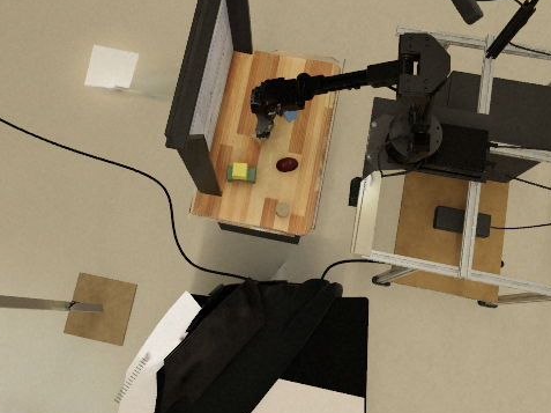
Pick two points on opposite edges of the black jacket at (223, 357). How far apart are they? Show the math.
Actual span: about 20.8 cm
Edges: (186, 329), (267, 392)
Span in the image = sqrt((267 - 186)^2 + (392 - 329)^2) = 103 px
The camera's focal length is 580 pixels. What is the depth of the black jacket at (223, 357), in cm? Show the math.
Depth = focal length * actual span / span in the image = 580 * 20.8 / 103 = 117.1 cm
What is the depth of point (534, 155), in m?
1.240
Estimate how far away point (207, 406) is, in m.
1.164
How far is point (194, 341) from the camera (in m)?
1.190
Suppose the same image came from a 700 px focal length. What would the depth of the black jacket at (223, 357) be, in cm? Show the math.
Depth = focal length * actual span / span in the image = 700 * 20.8 / 103 = 141.4 cm
